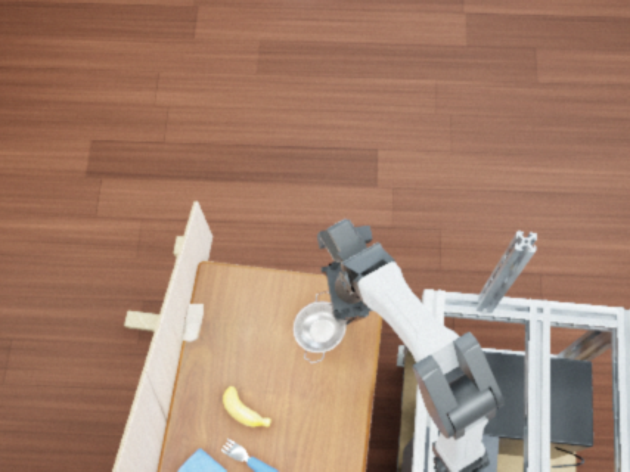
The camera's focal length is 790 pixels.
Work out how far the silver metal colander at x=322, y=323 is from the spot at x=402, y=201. About 0.87 meters.
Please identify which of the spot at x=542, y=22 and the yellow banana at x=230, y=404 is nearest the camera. The yellow banana at x=230, y=404.
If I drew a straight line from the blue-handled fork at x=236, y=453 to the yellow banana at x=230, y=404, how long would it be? About 0.09 meters.
